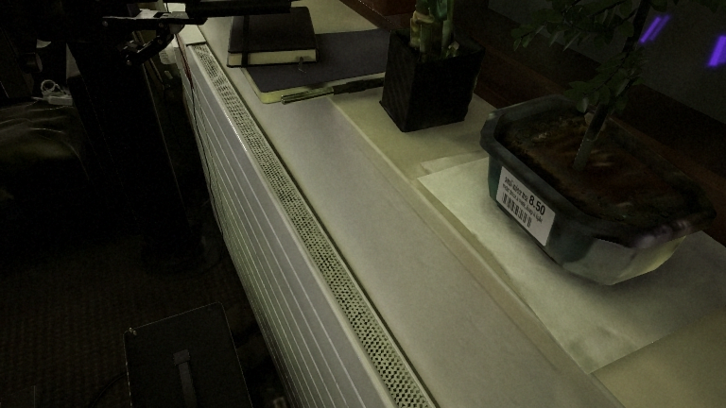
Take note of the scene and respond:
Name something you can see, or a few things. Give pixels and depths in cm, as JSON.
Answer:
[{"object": "pen", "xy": [346, 89], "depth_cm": 46.6}, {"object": "green plant", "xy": [579, 210], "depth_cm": 26.5}, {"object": "bamboo plant", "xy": [441, 92], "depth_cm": 40.7}, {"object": "black notebook", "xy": [246, 50], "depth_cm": 48.6}, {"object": "black column", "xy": [112, 90], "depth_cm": 133.0}]

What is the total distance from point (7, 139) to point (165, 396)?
3.849ft

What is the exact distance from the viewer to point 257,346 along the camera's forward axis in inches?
58.18

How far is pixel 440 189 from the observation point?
1.173ft

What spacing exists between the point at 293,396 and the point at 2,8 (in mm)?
873

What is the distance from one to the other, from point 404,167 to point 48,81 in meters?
1.786

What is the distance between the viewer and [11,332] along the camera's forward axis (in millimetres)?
1520

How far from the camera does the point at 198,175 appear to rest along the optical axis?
2.188 metres

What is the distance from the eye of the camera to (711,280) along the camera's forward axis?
0.289m

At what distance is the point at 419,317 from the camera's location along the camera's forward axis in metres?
0.412

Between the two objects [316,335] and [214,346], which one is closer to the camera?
[316,335]

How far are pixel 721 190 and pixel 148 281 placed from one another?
172.5cm

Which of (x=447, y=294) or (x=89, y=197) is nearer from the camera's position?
(x=447, y=294)

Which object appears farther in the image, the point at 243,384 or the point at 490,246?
the point at 243,384

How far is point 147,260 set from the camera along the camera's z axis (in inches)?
68.69

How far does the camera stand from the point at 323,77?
477mm

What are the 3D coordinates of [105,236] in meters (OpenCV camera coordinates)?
(-1.006, 0.127, 1.866)

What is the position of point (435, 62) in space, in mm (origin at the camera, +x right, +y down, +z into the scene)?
(58, -114, 386)
